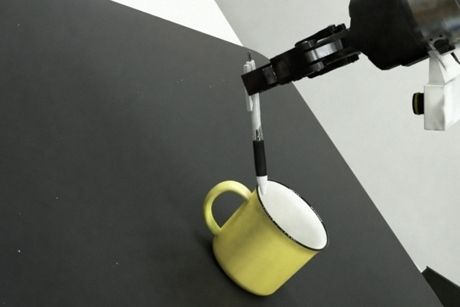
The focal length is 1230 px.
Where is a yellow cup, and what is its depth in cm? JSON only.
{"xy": [278, 248], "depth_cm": 124.1}
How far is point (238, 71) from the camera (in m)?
1.720
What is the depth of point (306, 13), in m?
2.633
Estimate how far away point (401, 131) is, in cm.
246.2
